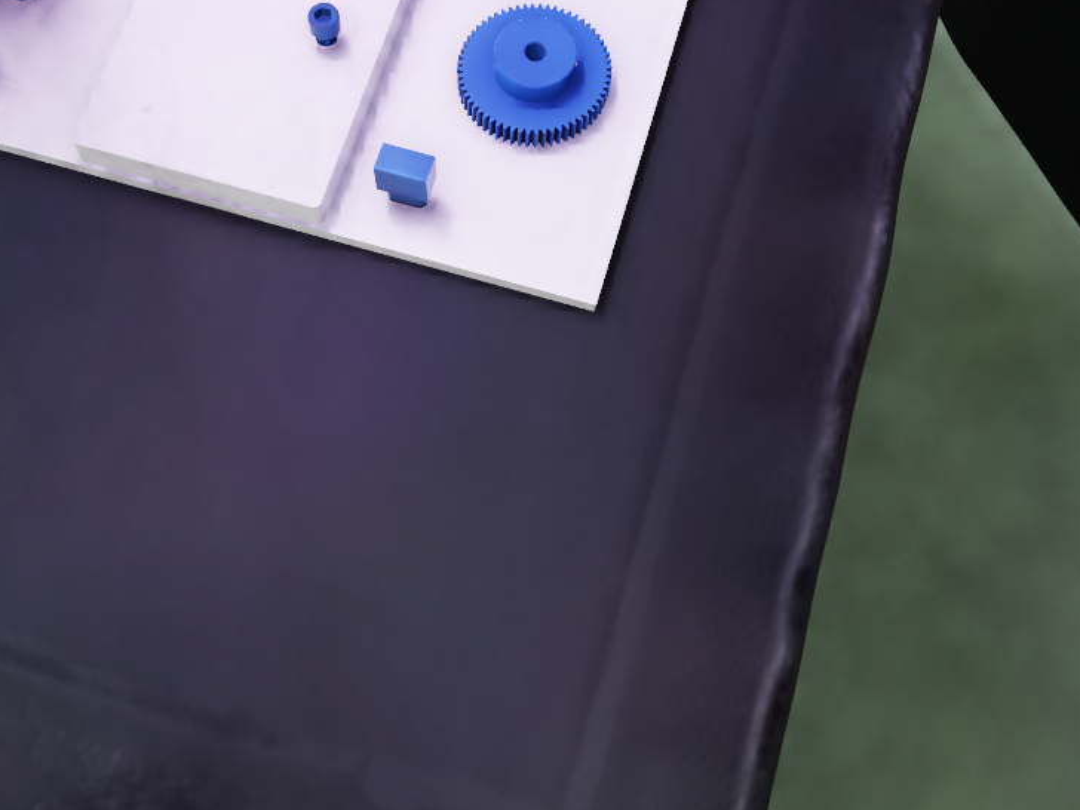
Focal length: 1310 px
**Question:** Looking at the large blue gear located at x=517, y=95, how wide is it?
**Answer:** 62 millimetres

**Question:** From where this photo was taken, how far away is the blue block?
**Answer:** 496 millimetres

